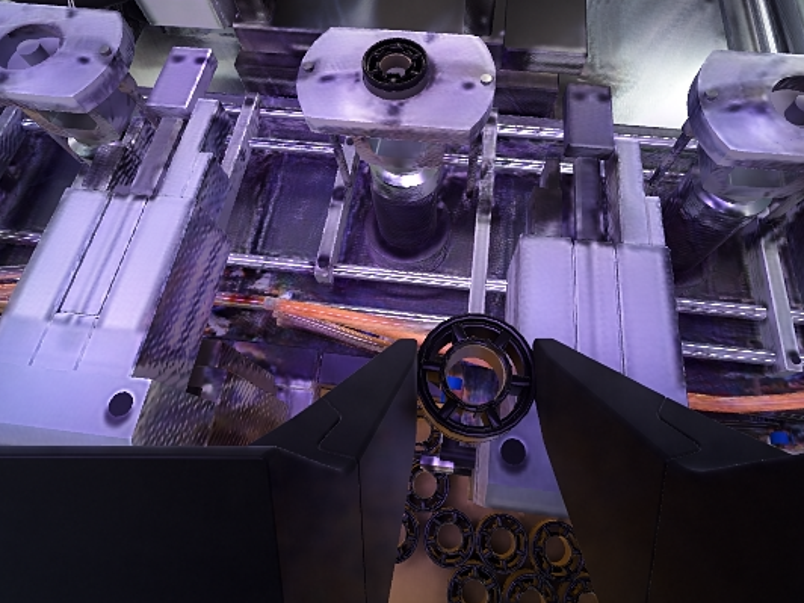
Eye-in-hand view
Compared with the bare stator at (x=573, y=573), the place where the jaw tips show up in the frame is higher.
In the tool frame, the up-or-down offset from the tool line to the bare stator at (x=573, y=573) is 16.2 cm down.
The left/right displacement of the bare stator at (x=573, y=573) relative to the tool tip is 6.1 cm to the right.
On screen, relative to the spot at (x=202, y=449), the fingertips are higher.
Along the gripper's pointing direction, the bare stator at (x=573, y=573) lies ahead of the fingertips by 9.2 cm.
